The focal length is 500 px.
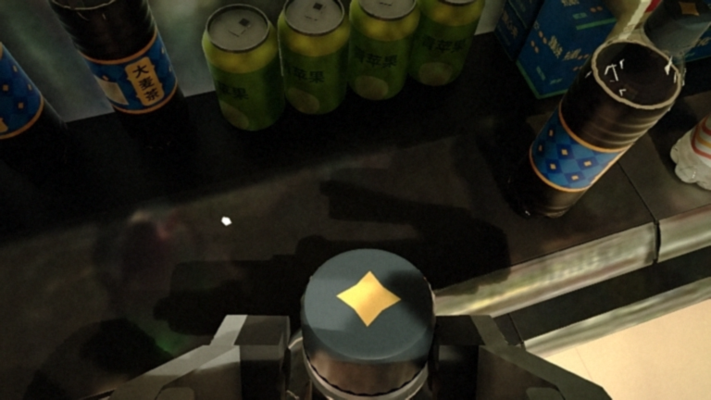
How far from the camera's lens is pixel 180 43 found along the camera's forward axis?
47.2 centimetres

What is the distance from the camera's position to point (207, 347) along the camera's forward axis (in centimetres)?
10.2

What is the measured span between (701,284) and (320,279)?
3.493 feet

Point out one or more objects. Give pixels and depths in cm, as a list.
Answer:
- green can (301, 36): 43.6 cm
- dark bottle (568, 158): 39.2 cm

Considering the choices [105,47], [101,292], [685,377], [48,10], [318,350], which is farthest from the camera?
[685,377]

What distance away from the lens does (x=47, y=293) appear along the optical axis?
433mm

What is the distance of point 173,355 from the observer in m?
0.416

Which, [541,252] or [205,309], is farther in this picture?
[541,252]

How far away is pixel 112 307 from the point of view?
431 mm

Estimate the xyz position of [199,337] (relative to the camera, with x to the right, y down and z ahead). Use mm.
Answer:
(-131, 116, 424)

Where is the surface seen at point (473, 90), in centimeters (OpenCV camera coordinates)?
(13.2, -12.2, 56.1)

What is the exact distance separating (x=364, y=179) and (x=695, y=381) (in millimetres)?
975

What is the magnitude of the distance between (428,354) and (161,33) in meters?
0.435

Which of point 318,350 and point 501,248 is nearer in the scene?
point 318,350

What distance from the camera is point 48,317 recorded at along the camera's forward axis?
0.424 m

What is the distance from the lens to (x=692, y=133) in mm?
492

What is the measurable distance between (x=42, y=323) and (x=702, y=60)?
2.464ft

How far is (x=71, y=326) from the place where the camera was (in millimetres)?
422
